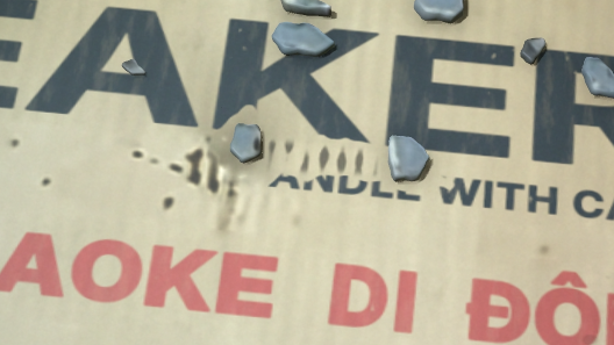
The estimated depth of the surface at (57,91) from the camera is 0.581 m.
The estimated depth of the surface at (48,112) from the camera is 0.576 m.
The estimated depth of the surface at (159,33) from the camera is 0.593 m.
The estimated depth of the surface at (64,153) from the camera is 0.568 m.
